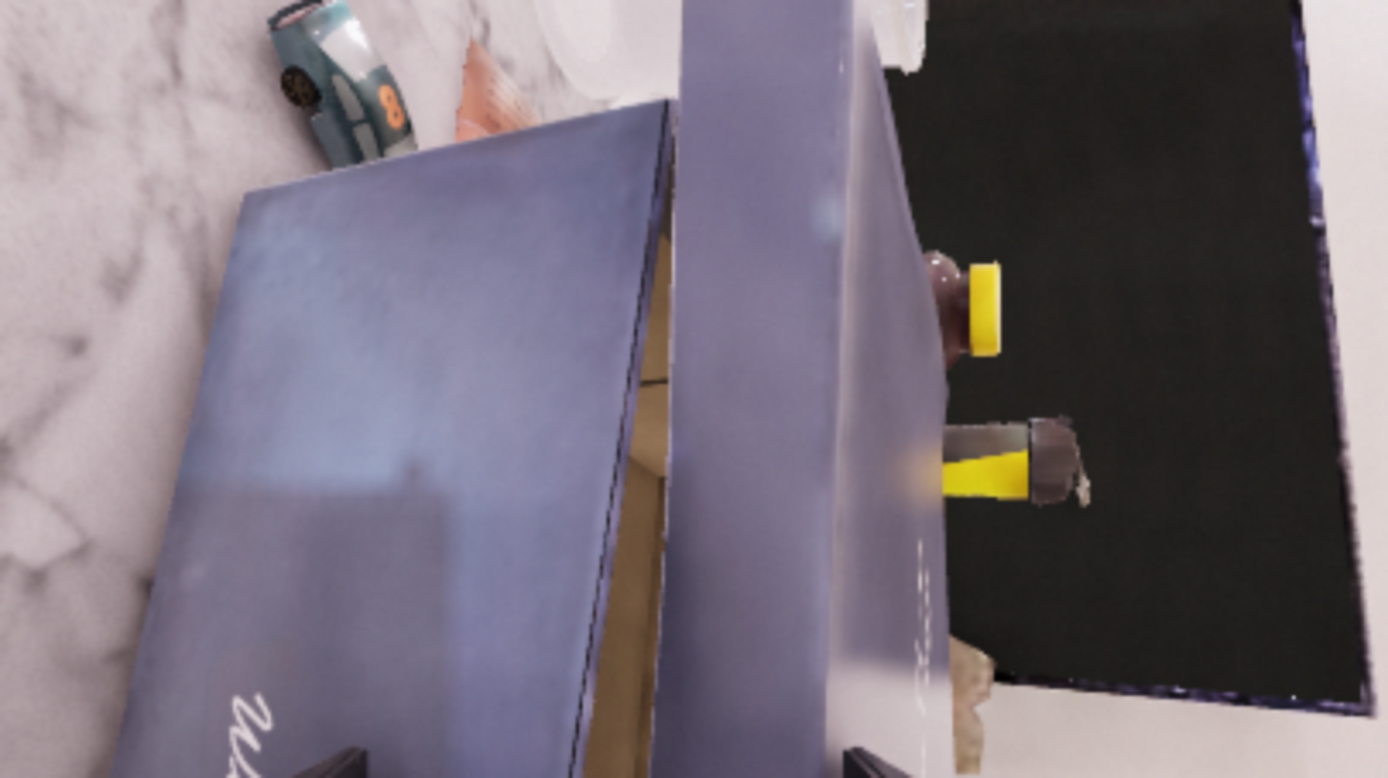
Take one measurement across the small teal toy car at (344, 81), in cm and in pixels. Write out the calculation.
Physical span ≈ 2.5 cm
Opposite edges: (302, 109), (381, 58)
Span in the image = √((381 − 302)² + (109 − 58)²) = 94 px
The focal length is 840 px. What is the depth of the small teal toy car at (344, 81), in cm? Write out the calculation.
Distance = focal length × physical span ÷ span in the image = 840 × 2.5 ÷ 94 = 22.3 cm
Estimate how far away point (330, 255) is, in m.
0.185
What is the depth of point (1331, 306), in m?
0.916
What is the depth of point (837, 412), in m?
0.122
